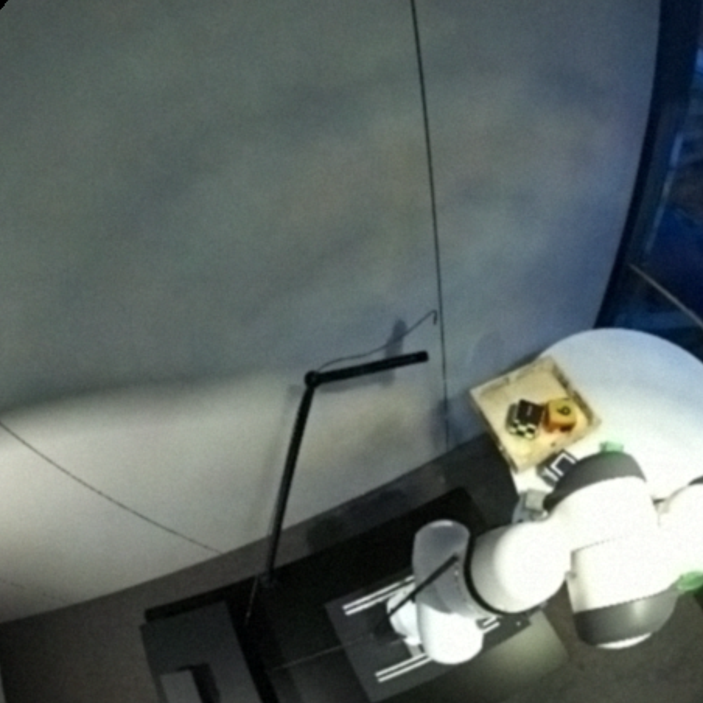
> is the toy cube near (520,423) behind the wooden tray near (501,392) depth-wise
Yes or no?
No
> Need to know the nearer one: the surface at (559,114) or the surface at (537,171).
Of the surface at (559,114) and the surface at (537,171), the camera is closer to the surface at (559,114).
> From the camera's point of view, is the multicoloured cube near (562,416) or the surface at (402,422) farther away?
Of the surface at (402,422) and the multicoloured cube near (562,416), the more distant from the viewpoint is the surface at (402,422).
> How much distance lies between the surface at (118,459) and the multicoloured cube near (562,416), point to point?
The direct distance between the surface at (118,459) and the multicoloured cube near (562,416) works out to 1.469m.
> Along the viewing direction, how far away is the surface at (118,459)?
From the lens, the surface at (118,459) is about 1.158m away.
> How far away does the surface at (31,352) sit from the point where this was shot?
The photo places the surface at (31,352) at a depth of 0.776m.
